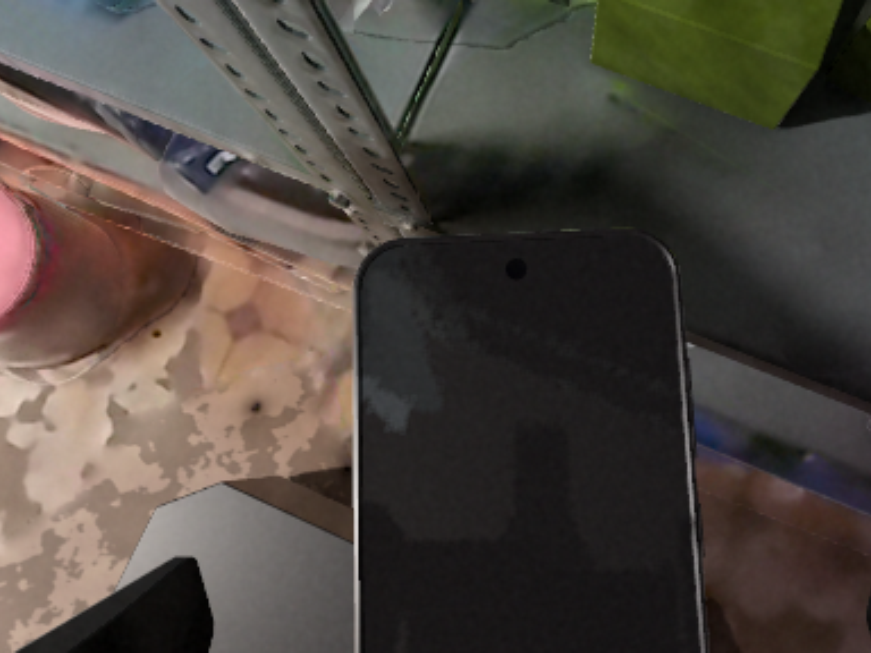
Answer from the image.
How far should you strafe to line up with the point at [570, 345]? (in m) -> 0.007 to the right
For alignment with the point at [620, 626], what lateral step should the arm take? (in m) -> 0.017 to the right
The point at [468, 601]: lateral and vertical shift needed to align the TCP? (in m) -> 0.015 to the left and 0.040 down
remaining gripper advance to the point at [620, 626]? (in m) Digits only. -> 0.033
